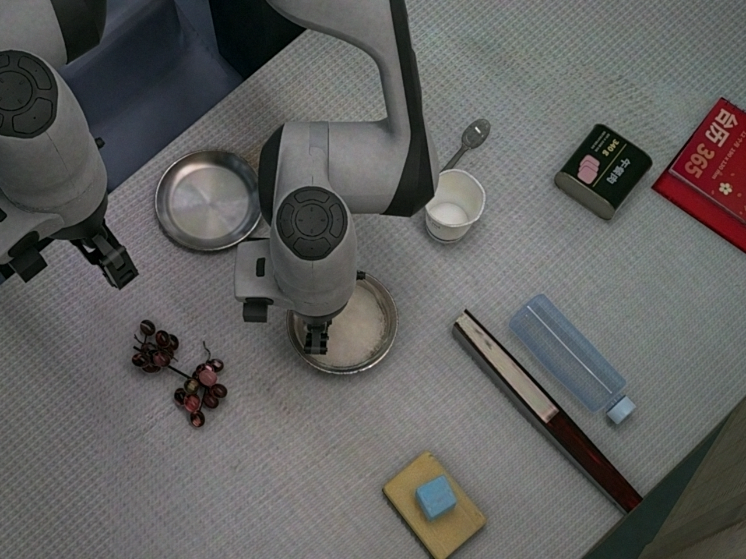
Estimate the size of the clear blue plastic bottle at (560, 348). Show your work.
Actual size ≈ 16.1 cm
Edge pixels: (521, 306), (615, 405)
Size in the image = √((615 - 521)² + (405 - 306)²) = 137 px
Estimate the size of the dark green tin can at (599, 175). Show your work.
Actual size ≈ 10.1 cm
Edge pixels: (578, 203), (627, 139)
Size in the image = √((627 - 578)² + (203 - 139)²) = 81 px
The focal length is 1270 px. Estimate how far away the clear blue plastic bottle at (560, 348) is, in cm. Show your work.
Depth = focal length · actual size / size in the image = 1270 · 16.1 / 137 = 149.2 cm
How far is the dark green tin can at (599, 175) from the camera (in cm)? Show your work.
Depth = focal length · actual size / size in the image = 1270 · 10.1 / 81 = 158.4 cm
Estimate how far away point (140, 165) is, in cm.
185.9
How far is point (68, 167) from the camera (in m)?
1.019
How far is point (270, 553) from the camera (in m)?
1.480
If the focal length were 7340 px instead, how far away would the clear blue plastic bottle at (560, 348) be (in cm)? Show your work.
Depth = focal length · actual size / size in the image = 7340 · 16.1 / 137 = 862.6 cm
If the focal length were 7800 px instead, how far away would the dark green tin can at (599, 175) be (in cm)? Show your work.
Depth = focal length · actual size / size in the image = 7800 · 10.1 / 81 = 972.6 cm
